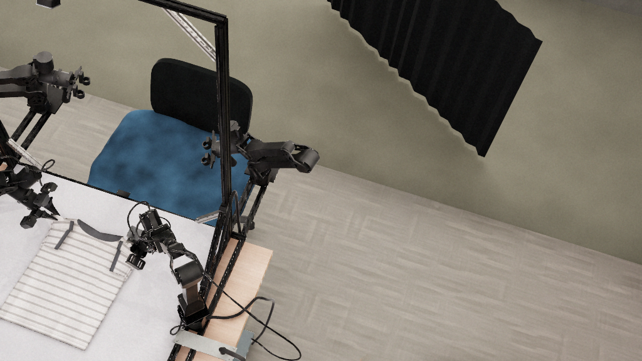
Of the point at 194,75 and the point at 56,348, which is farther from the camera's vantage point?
the point at 194,75

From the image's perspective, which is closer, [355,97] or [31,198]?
[31,198]

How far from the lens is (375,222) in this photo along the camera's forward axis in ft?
11.58

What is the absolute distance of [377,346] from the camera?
124.83 inches

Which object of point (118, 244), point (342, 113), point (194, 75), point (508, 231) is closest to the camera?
point (118, 244)

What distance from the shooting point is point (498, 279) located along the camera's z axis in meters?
3.42

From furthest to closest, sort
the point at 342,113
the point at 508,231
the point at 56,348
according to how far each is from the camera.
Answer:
the point at 342,113
the point at 508,231
the point at 56,348

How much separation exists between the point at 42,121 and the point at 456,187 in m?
2.08

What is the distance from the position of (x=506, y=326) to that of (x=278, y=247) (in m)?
1.15

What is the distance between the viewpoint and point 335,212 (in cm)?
354.3

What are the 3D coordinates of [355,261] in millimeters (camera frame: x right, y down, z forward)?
(167, 397, 3399)

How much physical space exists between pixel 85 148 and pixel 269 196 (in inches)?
39.19

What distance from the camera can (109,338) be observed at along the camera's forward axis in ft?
7.53

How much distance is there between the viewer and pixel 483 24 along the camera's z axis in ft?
10.86

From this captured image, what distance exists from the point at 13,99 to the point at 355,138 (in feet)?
6.09

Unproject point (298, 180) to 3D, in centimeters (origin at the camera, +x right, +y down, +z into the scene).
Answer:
(-11.6, -0.2, 362.8)

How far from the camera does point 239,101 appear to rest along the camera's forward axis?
9.631 feet

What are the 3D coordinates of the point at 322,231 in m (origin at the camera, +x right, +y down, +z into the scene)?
(0.008, 0.256, 3.474)

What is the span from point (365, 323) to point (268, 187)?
87.1cm

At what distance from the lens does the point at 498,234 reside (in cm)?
356.4

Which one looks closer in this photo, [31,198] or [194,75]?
[31,198]

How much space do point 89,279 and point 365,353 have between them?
4.353ft

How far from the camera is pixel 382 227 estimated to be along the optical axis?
351.9 centimetres
